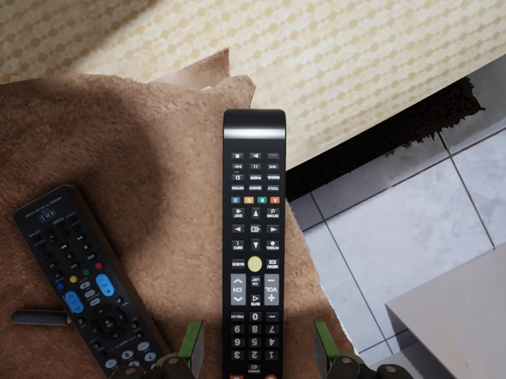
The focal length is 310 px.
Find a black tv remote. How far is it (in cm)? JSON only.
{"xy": [259, 201], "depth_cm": 22.1}
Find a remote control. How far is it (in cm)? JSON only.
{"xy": [74, 256], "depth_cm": 22.8}
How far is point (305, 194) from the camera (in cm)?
101.0
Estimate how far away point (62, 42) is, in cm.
30.6
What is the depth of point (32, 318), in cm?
23.9
